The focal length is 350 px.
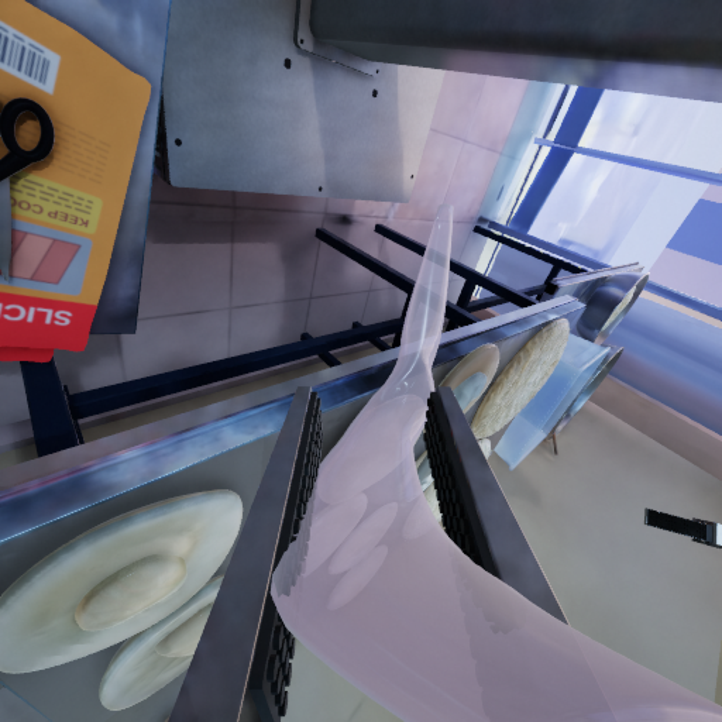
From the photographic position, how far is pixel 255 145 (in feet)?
1.887

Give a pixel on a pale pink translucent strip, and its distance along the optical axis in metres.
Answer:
[357,585], 0.048 metres

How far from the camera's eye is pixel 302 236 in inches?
43.91

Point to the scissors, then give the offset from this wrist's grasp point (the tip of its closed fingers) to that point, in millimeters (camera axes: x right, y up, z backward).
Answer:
[16, 158], offset (-240, 157, -123)

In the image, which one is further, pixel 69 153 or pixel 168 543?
pixel 69 153

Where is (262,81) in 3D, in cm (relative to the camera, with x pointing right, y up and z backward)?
(-14.9, 42.6, -53.1)

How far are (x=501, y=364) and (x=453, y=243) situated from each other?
1.286 m

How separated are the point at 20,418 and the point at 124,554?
0.964m

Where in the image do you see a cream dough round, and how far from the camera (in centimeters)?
[100,583], 21.9 centimeters

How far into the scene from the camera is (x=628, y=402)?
1.538m

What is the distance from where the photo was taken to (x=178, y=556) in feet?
0.848

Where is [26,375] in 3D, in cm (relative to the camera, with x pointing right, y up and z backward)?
(-37.3, -1.6, -38.9)

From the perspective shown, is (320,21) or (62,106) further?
(320,21)

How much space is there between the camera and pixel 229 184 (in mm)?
581

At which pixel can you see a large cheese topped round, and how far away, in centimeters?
(501,394), 59.4 centimeters

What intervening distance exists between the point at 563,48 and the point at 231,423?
0.428 metres

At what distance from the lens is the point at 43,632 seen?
21.0 centimetres

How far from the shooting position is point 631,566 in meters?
0.961

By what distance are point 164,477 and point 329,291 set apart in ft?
3.798

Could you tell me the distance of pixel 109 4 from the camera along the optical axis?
24.8 cm

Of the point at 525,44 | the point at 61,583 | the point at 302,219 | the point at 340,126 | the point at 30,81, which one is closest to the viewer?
the point at 61,583
